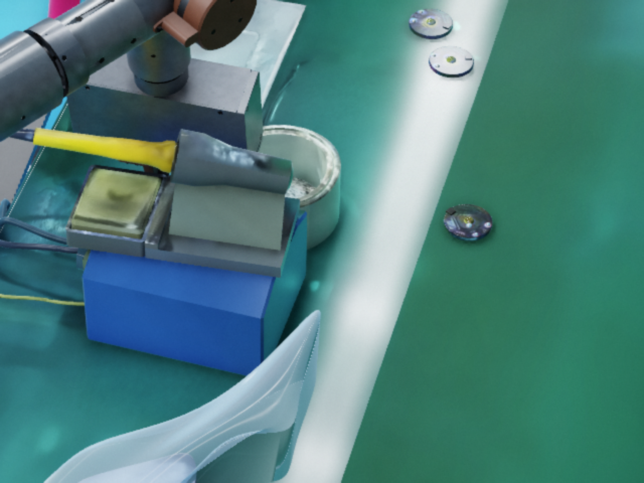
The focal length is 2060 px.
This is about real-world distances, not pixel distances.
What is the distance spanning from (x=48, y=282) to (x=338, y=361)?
245mm

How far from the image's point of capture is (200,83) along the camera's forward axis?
5.140 ft

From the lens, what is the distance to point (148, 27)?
140.5cm

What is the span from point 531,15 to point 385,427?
519 millimetres

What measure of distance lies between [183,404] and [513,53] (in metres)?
0.506

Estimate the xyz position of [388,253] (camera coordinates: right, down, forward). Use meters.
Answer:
(0.055, 0.009, 1.678)

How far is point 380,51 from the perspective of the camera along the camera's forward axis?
186.0 cm

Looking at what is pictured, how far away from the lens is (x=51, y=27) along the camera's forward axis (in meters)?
1.369

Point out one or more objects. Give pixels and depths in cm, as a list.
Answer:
- yellow soldering iron (103, 146): 151.7 cm
- small round disc (463, 220): 170.1 cm
- blue soldering station (182, 320): 155.3 cm
- yellow sponge (102, 213): 155.3 cm

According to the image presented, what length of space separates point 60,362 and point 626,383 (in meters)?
0.436

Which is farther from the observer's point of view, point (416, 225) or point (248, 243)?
point (416, 225)

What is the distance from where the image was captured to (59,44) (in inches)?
53.68

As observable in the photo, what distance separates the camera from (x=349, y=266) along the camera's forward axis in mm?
1667

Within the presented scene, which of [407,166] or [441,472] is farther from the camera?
[407,166]

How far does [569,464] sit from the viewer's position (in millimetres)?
1526

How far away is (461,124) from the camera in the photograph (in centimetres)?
179.3

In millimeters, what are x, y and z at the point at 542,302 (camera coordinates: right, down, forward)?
(177, 49, 1643)

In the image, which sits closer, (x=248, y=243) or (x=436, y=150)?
(x=248, y=243)
